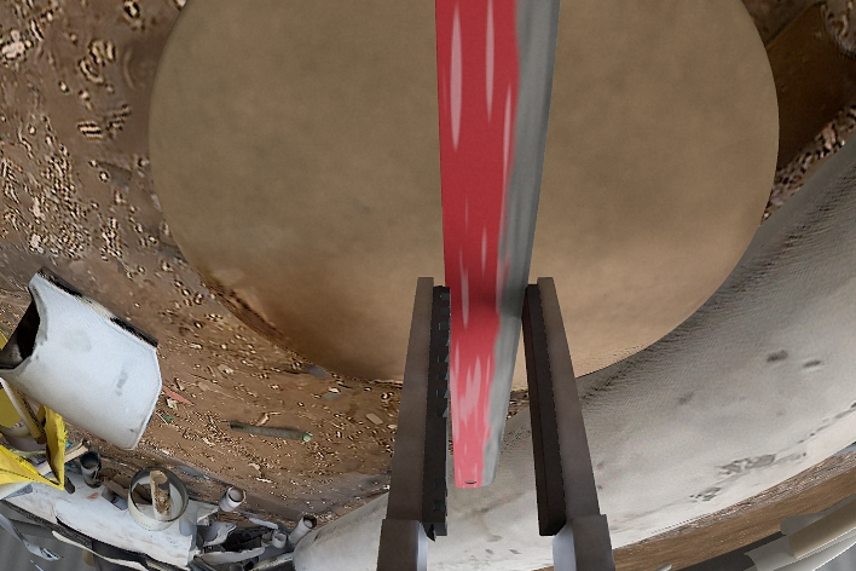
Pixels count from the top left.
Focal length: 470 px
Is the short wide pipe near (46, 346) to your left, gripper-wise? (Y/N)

Y

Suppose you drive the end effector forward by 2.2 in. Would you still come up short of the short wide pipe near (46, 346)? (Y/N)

N

